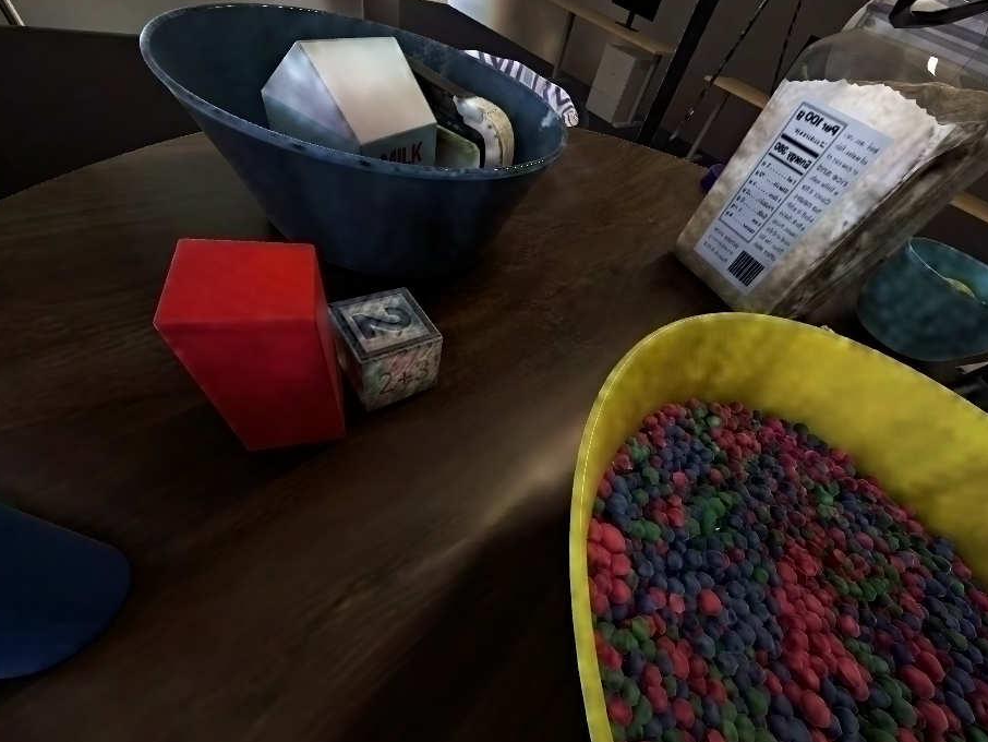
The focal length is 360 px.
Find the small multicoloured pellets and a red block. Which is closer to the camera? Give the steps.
Small multicoloured pellets: at (731, 425), depth ~ 12.8 cm
Red block: at (225, 308), depth ~ 7.9 cm
Depths: 7.9 < 12.8
Closer: red block
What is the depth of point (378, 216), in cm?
14.1
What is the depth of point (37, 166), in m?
0.787
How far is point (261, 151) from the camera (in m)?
0.120
